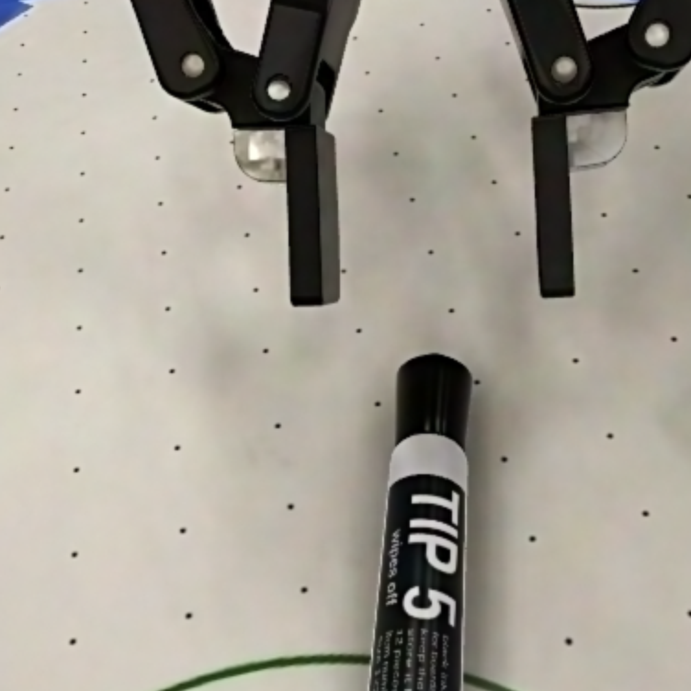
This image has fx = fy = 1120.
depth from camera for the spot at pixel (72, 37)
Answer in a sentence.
Seen from the camera, the spot at pixel (72, 37) lies at a depth of 441 mm.

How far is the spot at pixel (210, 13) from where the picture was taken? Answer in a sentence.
From where the picture was taken, the spot at pixel (210, 13) is about 253 mm away.

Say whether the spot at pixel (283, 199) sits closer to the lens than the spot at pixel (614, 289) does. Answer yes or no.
No

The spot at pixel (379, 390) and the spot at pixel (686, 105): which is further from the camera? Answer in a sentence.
Of the spot at pixel (379, 390) and the spot at pixel (686, 105), the one sitting further away is the spot at pixel (686, 105).

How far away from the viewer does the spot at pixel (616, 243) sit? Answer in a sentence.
The camera sees the spot at pixel (616, 243) at a depth of 310 mm.

